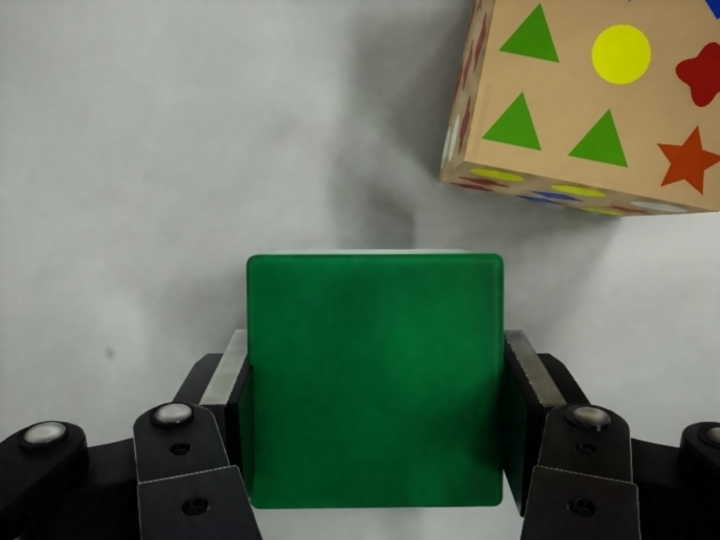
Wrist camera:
| sensor-to-green block at (387, 386) distance | 130mm |
| the point at (691, 28) depth | 136mm |
| deeper object, the point at (652, 433) vs the point at (624, 8) | the point at (652, 433) |
| the point at (624, 8) → the green block at (387, 386) length | 89mm |
| the point at (404, 518) vs the point at (584, 476) closest | the point at (584, 476) |
| the point at (190, 236) observed depth | 193mm |
